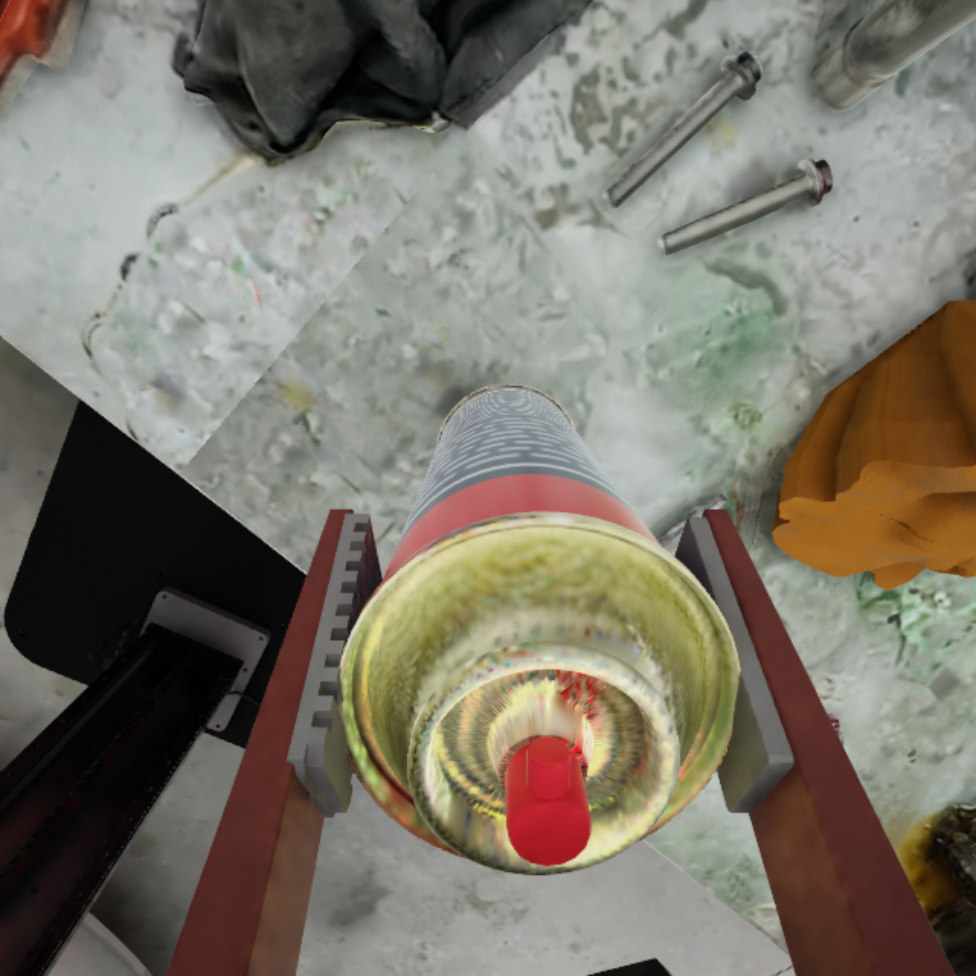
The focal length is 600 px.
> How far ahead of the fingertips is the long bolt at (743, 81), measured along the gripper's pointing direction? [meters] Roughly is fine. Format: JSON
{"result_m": 0.19}
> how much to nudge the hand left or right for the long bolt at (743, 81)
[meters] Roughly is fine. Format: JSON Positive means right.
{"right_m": 0.08}
